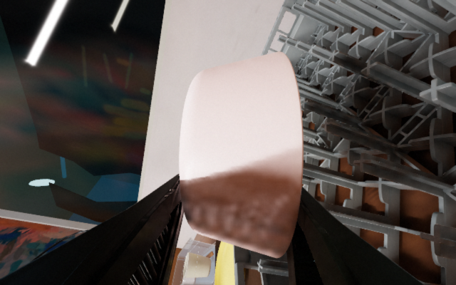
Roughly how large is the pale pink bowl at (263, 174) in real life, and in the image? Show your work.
Real span ≈ 8.6 cm
Edges: (241, 60), (241, 247)
Span in the image = 247 − 60 = 187 px
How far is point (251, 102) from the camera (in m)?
0.071
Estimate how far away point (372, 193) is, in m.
0.205
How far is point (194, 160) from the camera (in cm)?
7.2
